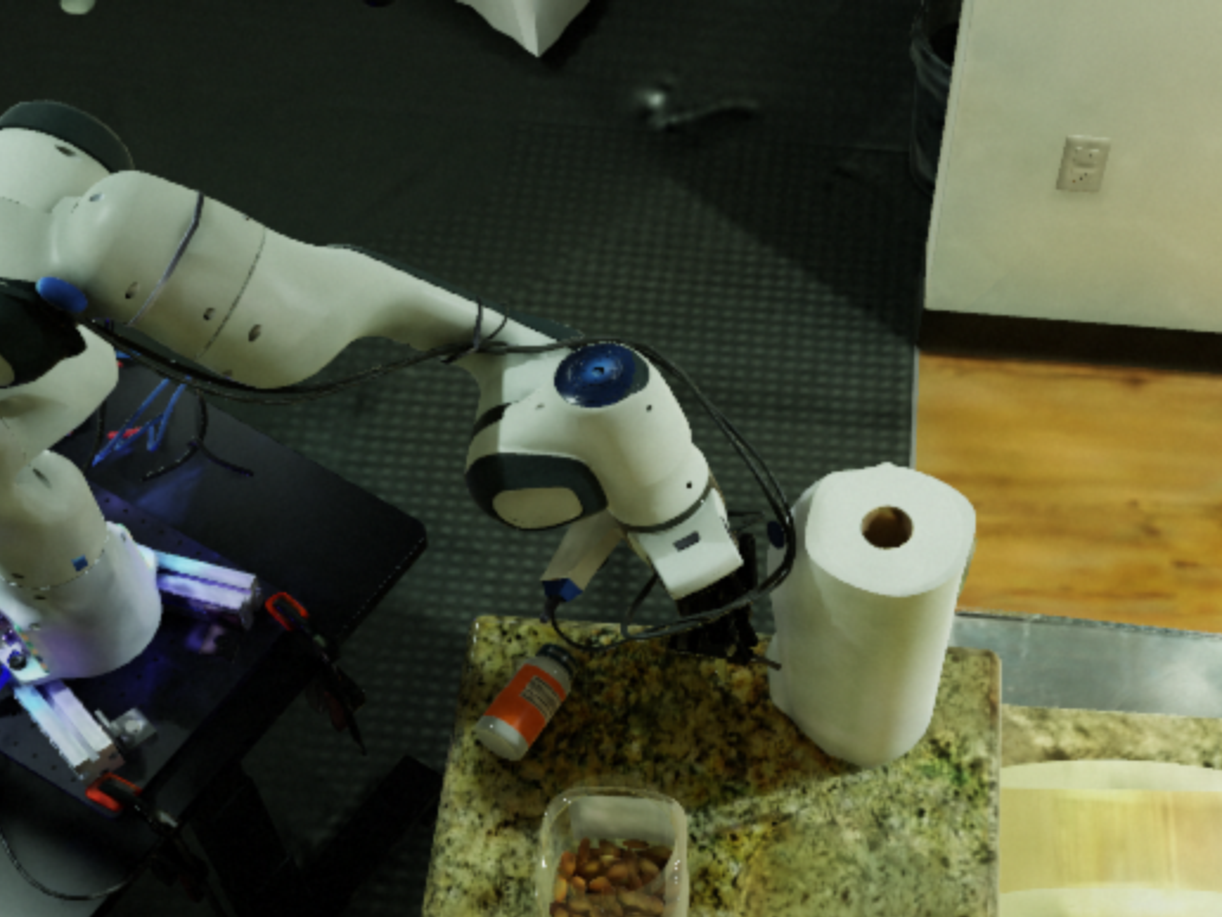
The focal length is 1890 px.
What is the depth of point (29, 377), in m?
1.340
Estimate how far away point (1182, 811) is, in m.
1.835
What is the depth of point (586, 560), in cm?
155.6
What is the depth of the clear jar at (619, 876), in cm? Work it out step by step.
Real size ≈ 12.2 cm
Endpoints: (535, 876), (689, 876)
Size in the image = 689 − 535 = 154 px
Depth = focal length × real size ÷ size in the image = 1890 × 12.2 ÷ 154 = 149.7 cm
